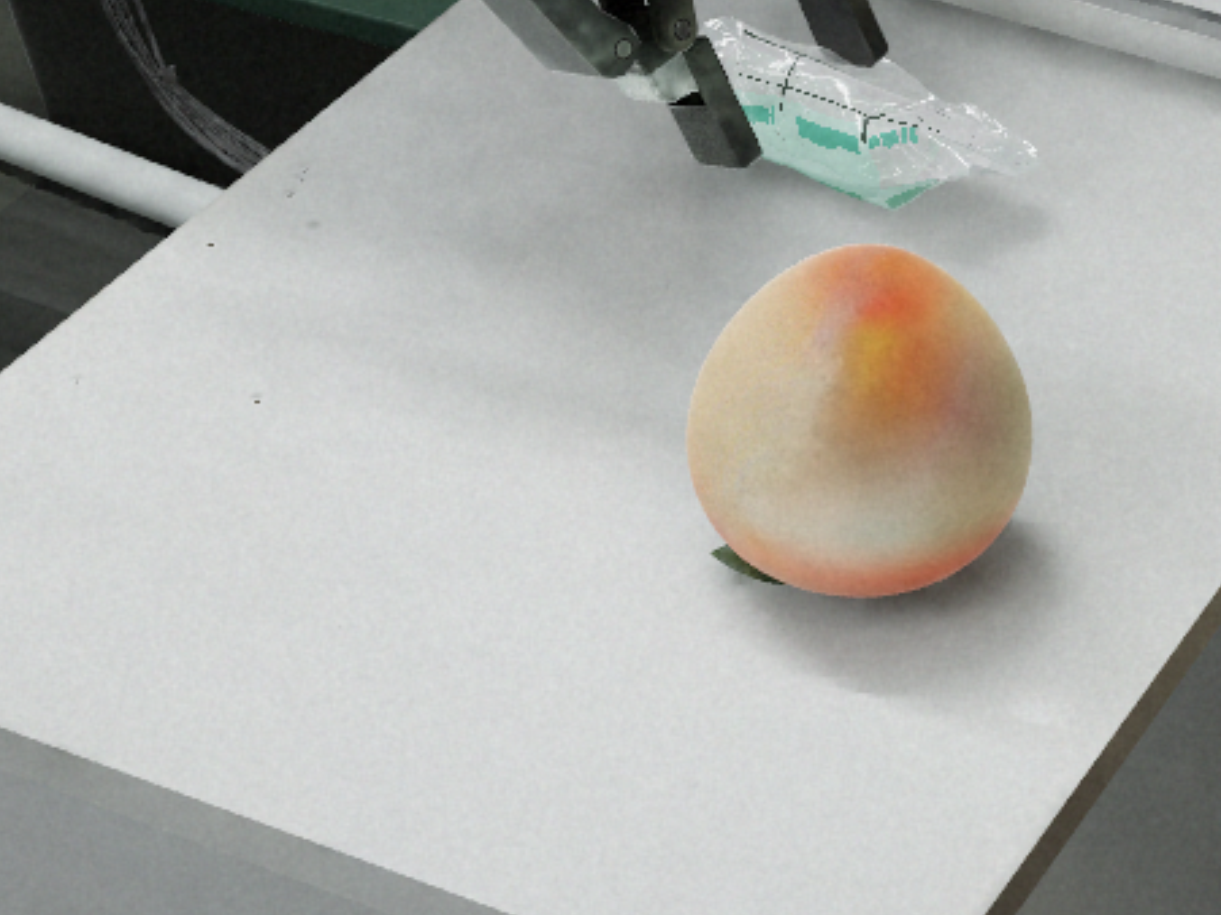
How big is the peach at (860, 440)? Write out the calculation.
True size: about 7.7 cm
Edges: (814, 255), (898, 592)
Size in the image = sqrt((898 - 814)^2 + (592 - 255)^2) = 347 px
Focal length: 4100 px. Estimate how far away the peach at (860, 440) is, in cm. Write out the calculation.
Depth = focal length * true size / size in the image = 4100 * 7.7 / 347 = 91.0 cm
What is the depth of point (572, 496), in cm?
95.3
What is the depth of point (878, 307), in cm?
88.6
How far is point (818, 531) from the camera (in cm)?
88.8
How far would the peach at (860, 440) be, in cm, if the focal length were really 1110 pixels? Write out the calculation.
Depth = focal length * true size / size in the image = 1110 * 7.7 / 347 = 24.6 cm
